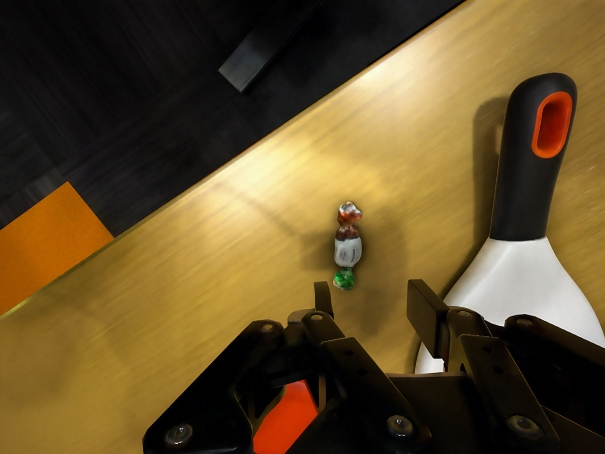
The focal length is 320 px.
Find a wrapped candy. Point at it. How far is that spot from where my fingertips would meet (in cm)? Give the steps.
Where the fingertips would meet: pixel (366, 297), depth: about 16.9 cm
Wrapped candy: pixel (345, 255), depth: about 22.8 cm
Forward = object depth - fingertip depth = 22.8 - 16.9 = 5.9 cm
Right of the fingertips: about -0.3 cm
Down from the fingertips: about -1.7 cm
Straight-line distance = sqrt(forward^2 + right^2 + down^2) = sqrt(5.9^2 + (-0.3)^2 + (-1.7)^2) = 6.1 cm
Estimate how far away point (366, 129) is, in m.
0.225
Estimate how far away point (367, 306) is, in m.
0.253
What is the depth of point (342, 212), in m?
0.226
